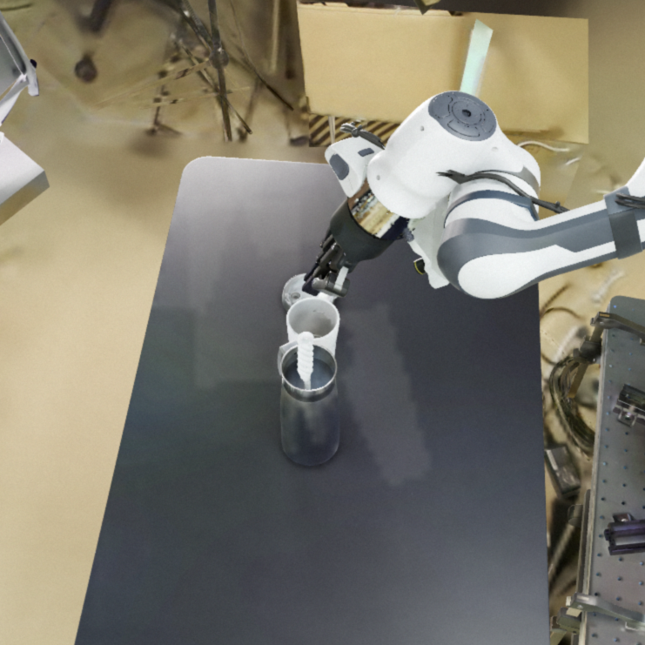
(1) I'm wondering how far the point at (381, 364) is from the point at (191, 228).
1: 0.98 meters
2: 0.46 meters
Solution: 2: 0.46 meters
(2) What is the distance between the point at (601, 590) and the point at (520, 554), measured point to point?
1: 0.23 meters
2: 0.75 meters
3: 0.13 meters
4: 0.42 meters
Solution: 3: 0.13 meters
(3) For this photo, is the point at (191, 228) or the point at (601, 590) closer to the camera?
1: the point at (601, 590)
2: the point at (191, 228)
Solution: 1: the point at (601, 590)
